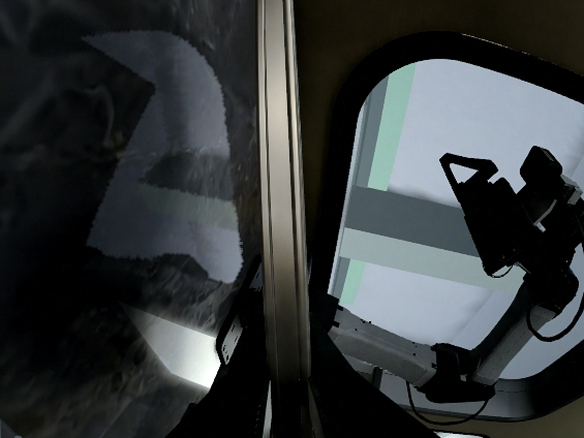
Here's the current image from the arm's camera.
Question: ok so point (128, 75) and point (173, 273), which one is further away from the camera in this shot
Answer: point (173, 273)

Question: Which one is more distant from the lens: point (506, 6) or point (260, 363)?
Answer: point (506, 6)

Question: Quick one: depth of point (74, 317)?
Answer: 186 millimetres

